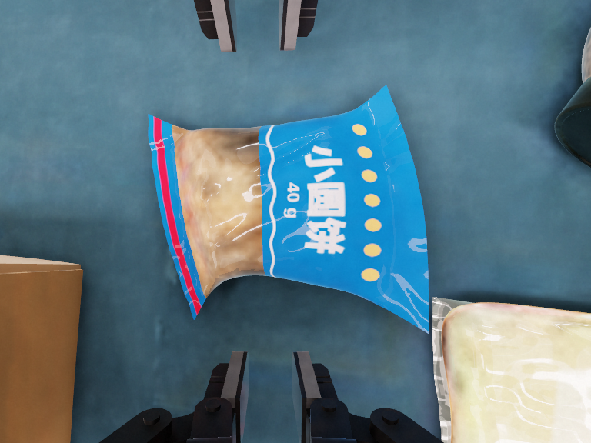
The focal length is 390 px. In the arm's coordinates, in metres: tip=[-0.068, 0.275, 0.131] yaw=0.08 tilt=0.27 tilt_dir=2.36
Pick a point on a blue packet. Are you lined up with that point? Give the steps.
Blue packet: at (249, 220)
Spot straight below the gripper: (289, 343)
Offset right in the image ~ -0.012 m
Offset up in the image ~ 0.068 m
Image right, in the arm's axes = (cos(yaw), sin(yaw)) = (cos(0.08), sin(0.08)) = (0.997, 0.080)
Image up, in the arm's axes = (-sin(yaw), cos(yaw)) = (-0.080, 0.997)
Move = offset right * image right + offset up * image up = -0.012 * (0.997, 0.080) + 0.068 * (-0.080, 0.997) = (-0.017, 0.067) m
New position = tip + move = (-0.068, 0.275) + (-0.017, 0.067) = (-0.085, 0.342) m
Length of the move = sqrt((-0.017)**2 + 0.067**2) = 0.069 m
Lined up (within 0.02 m)? 0.069 >= 0.02, so no
